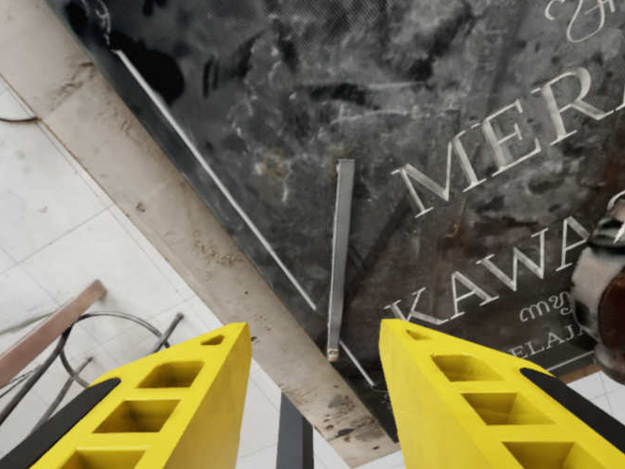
Relative to the gripper, the long chisel seen at [339, 264] is on the right.
Relative to the gripper, the spot at pixel [331, 290] is on the right.
Relative to the gripper, the spot at pixel [281, 296] is on the left.
The axial distance from the jaws to the long chisel seen at [339, 264] is 8 centimeters.
